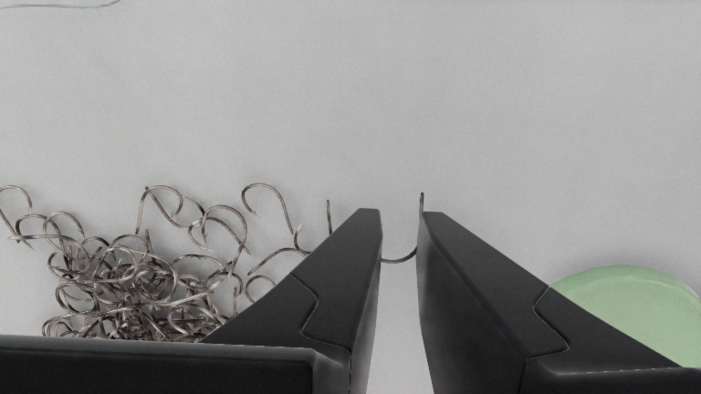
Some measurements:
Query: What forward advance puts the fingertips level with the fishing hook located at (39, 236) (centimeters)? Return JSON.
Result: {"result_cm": 2.4}
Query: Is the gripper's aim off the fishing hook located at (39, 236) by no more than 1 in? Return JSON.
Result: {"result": false}
